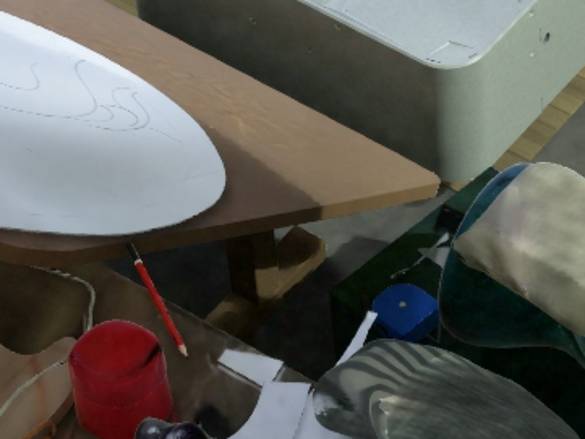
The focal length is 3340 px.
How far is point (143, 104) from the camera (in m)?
3.479
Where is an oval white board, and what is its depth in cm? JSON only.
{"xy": [55, 157], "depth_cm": 324.9}
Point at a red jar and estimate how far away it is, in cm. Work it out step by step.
Location: (115, 430)
Edges: (77, 420), (173, 403)
Apparent size = √((173 − 77)² + (420 − 403)²) = 97 px
Real size ≈ 8.6 cm
Distance = focal length × real size / apparent size = 3340 × 8.6 / 97 = 296.1 cm
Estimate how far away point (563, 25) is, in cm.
374.9
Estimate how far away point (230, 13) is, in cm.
377.7
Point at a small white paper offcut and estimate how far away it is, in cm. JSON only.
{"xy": [250, 370], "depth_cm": 301.2}
